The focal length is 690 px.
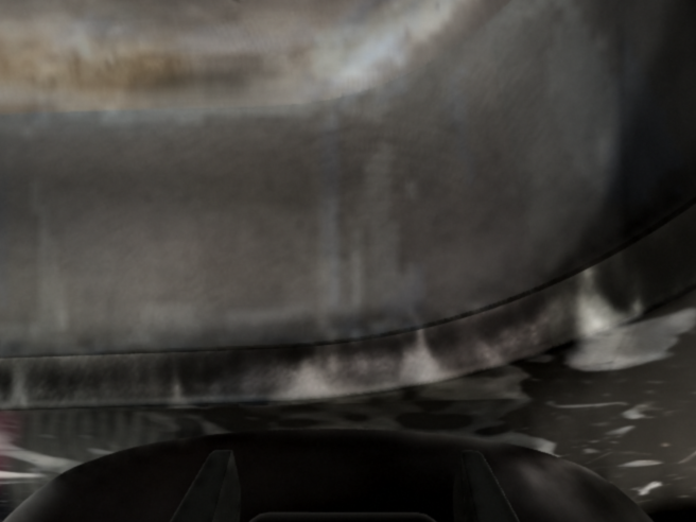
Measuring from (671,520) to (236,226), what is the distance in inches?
15.27

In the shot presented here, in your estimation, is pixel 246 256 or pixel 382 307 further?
pixel 246 256

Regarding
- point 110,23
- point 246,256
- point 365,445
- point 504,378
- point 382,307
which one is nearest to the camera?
point 365,445

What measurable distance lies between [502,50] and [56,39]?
0.18 meters

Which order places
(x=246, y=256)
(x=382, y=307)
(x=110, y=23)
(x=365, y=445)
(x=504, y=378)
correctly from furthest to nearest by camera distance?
(x=110, y=23), (x=246, y=256), (x=382, y=307), (x=504, y=378), (x=365, y=445)

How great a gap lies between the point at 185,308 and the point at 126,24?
0.407 feet

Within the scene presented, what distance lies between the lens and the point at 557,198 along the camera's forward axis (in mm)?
215

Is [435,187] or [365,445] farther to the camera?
[435,187]

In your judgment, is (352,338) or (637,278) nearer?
(637,278)

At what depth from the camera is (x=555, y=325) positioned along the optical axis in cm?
20.5

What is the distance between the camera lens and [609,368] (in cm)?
21.7

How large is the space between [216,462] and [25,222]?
8.37 inches

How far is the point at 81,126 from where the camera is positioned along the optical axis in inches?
11.75

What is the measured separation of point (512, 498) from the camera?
6.86 inches

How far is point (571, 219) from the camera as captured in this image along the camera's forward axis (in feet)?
0.68

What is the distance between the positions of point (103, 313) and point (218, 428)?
0.06 metres

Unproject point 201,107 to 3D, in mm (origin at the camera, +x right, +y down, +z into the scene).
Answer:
(-63, -66, 298)

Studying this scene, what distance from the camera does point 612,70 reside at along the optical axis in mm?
203

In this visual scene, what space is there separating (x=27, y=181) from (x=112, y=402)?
0.10 meters

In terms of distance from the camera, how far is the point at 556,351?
0.20 metres

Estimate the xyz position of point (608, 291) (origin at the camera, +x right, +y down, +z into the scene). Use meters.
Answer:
(0.073, 0.008, 0.192)

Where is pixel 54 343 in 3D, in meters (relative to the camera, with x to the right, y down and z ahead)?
(-0.110, 0.031, 0.260)

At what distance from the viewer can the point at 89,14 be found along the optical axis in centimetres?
28.9
